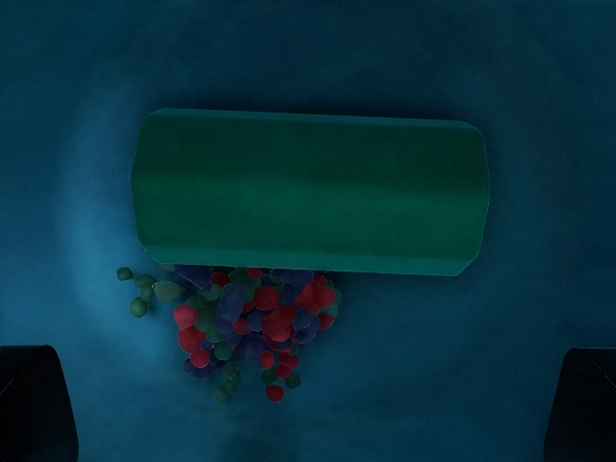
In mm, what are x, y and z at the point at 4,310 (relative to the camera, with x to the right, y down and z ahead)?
(-63, 16, 95)

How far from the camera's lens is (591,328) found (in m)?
0.103

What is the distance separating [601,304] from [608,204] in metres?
0.022

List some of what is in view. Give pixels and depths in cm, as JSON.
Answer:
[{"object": "gravel", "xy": [228, 388], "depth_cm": 12.3}]

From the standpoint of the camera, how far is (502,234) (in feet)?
0.357

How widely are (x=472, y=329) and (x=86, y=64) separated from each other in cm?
10.7

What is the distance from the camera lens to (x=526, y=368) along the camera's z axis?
0.372ft

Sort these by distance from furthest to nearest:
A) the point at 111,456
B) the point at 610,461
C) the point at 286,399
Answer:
the point at 286,399 → the point at 111,456 → the point at 610,461

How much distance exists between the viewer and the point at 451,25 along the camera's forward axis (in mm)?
93

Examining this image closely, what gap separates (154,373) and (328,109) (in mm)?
80

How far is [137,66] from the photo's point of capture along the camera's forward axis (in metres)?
0.096

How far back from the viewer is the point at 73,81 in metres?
0.091

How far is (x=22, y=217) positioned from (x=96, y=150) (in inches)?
0.80

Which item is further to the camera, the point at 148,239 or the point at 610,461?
the point at 148,239

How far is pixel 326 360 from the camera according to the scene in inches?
4.81

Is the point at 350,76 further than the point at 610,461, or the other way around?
the point at 350,76

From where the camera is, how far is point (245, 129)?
0.262 feet

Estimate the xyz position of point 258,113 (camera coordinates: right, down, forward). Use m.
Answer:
(-0.010, -0.023, 0.089)
